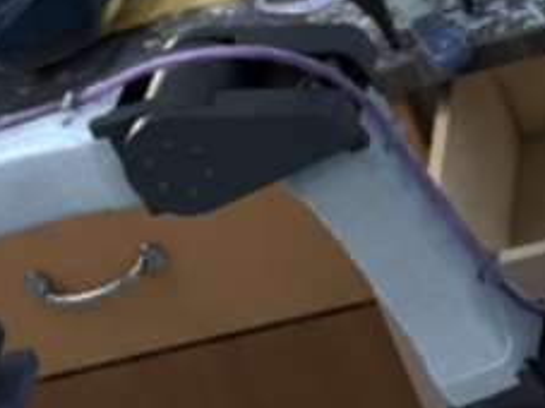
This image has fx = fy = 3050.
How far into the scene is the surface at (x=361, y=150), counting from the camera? I'd estimate 1.60 meters.
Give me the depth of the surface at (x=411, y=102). The depth is 2.02 meters.
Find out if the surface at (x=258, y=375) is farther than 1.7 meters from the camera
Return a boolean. true
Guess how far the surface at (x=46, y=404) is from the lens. I'd say 2.19 meters.
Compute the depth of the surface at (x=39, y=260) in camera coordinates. About 2.11 meters from the camera.
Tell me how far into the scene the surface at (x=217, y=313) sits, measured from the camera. 2.12 meters.
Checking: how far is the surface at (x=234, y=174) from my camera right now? Roughly 1.61 meters from the viewpoint.
